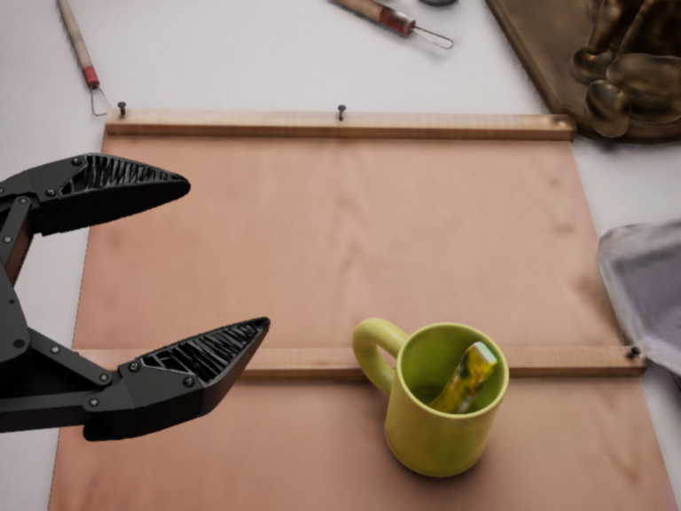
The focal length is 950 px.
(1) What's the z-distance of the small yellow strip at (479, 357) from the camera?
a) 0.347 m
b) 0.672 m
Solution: b
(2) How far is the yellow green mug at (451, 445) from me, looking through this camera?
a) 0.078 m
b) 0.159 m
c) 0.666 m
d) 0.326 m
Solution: c
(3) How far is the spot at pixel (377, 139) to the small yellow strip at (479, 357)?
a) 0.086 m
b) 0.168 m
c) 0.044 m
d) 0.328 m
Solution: d
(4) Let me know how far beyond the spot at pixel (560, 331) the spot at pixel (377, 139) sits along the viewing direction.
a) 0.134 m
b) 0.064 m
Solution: a
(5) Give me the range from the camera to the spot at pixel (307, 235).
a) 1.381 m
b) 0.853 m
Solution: b
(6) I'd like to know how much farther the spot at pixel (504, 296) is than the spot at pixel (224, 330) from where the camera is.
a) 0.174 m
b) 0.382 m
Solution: b
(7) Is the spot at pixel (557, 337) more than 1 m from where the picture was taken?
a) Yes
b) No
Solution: b
